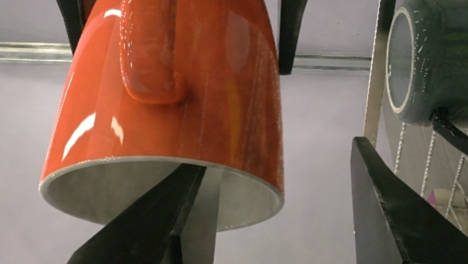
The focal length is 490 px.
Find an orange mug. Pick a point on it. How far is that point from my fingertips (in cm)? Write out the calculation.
Where the fingertips would meet: at (286, 170), depth: about 18.8 cm
Orange mug: at (213, 92), depth: about 15.0 cm
Forward = object depth - fingertip depth = 15.0 - 18.8 = -3.8 cm
Right of the fingertips: about -2.3 cm
Down from the fingertips: about -2.9 cm
Straight-line distance = sqrt(forward^2 + right^2 + down^2) = sqrt((-3.8)^2 + (-2.3)^2 + (-2.9)^2) = 5.3 cm
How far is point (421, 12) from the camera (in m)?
0.29
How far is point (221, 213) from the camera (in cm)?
20.5
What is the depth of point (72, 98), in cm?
15.5
